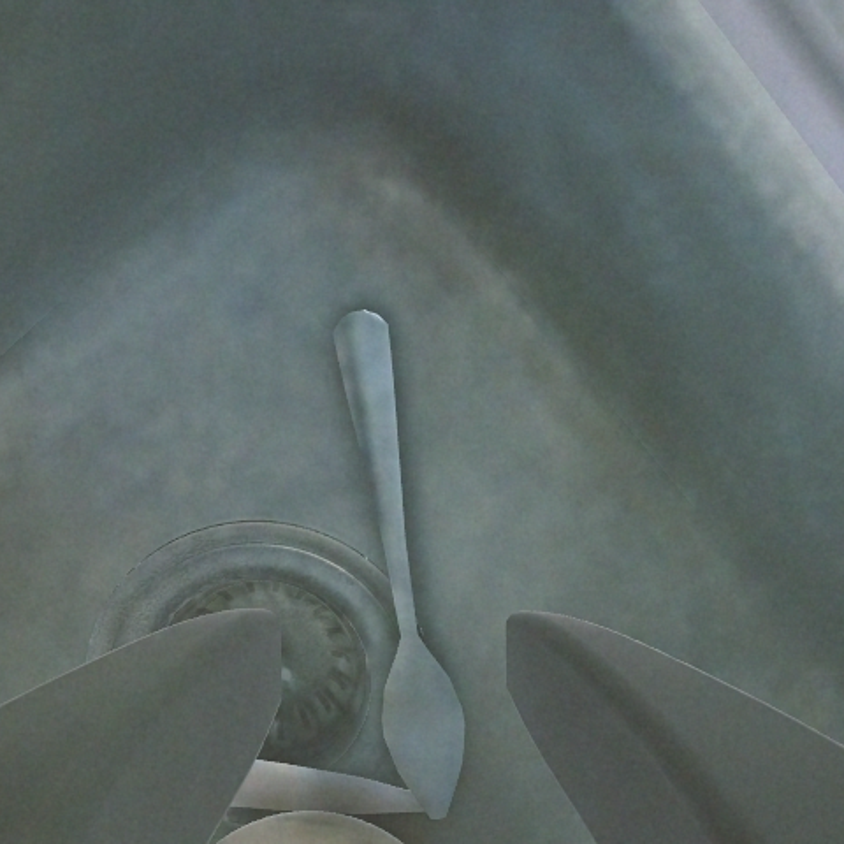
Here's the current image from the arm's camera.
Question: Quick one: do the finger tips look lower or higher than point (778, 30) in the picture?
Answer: The finger tips are lower in the picture.

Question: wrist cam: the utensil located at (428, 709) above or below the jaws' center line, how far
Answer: 0.094 m down.

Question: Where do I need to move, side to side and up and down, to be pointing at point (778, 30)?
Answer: 0.059 m to the right and 0.090 m up.

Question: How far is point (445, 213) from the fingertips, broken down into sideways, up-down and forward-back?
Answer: 0.022 m to the right, 0.084 m up and 0.200 m forward in the hand's frame.

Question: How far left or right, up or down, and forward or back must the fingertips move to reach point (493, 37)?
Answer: 0.023 m to the right, 0.105 m up and 0.075 m forward.

